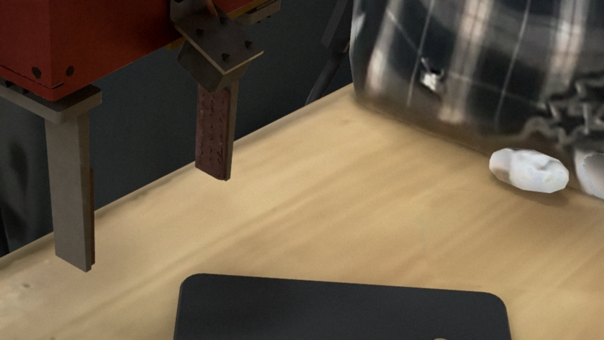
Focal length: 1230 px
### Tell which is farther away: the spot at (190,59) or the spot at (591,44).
The spot at (591,44).

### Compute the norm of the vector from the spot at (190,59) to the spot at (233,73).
About 20 millimetres.

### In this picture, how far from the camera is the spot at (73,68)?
About 492 millimetres.

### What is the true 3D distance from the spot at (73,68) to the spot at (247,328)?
About 191 millimetres.

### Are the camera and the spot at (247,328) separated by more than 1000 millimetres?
Nope.

